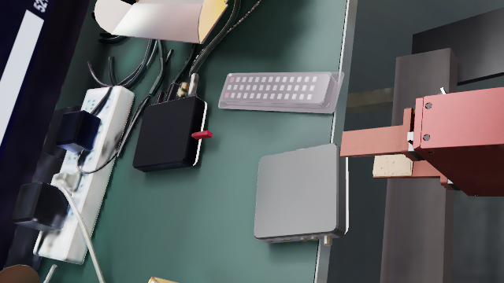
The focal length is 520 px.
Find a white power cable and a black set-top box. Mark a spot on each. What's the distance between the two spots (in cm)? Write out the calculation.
White power cable: at (99, 273), depth: about 73.0 cm
Black set-top box: at (183, 119), depth: about 73.8 cm
Offset in the image plane: about 24.8 cm
Depth offset = 73.8 - 73.0 = 0.8 cm
Distance = sqrt(offset in the image plane^2 + depth offset^2) = sqrt(24.8^2 + 0.8^2) = 24.8 cm
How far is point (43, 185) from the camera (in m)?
0.77
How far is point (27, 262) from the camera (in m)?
0.85
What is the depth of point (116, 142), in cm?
84.0
